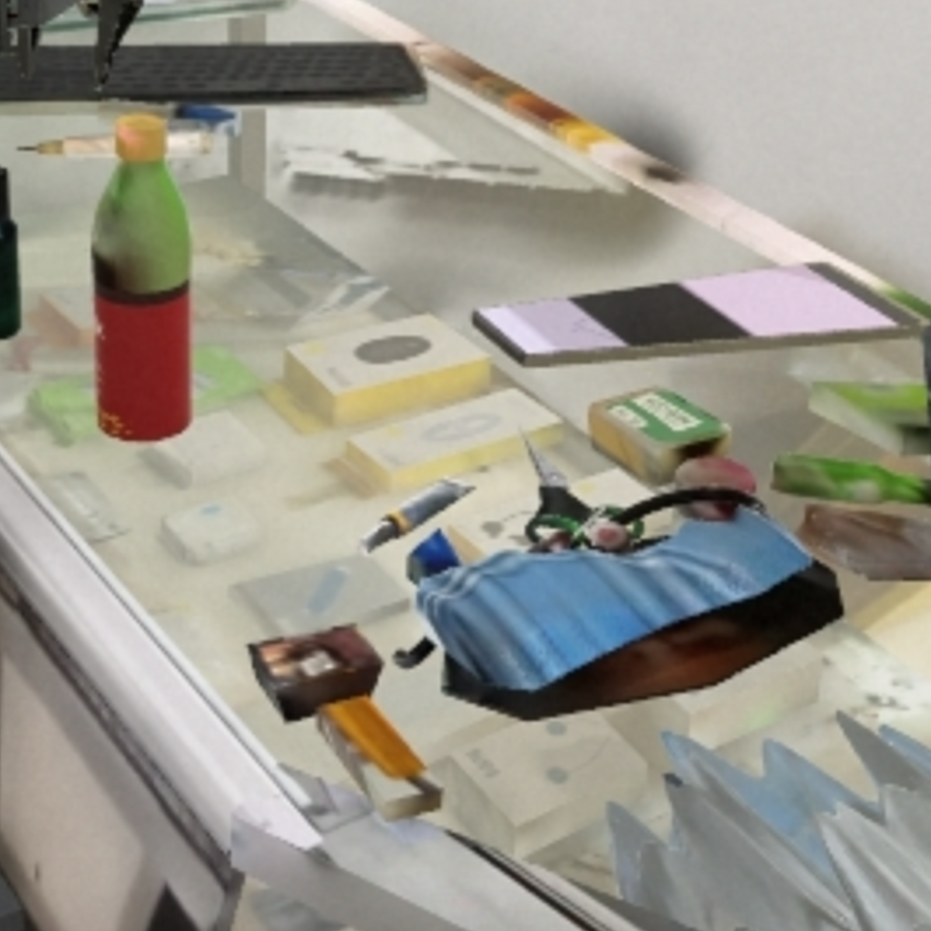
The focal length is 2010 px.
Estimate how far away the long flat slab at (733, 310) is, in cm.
142.3
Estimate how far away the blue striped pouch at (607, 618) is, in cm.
105.2
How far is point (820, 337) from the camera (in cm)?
133.0
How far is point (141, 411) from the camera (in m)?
1.168
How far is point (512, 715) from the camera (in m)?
0.958
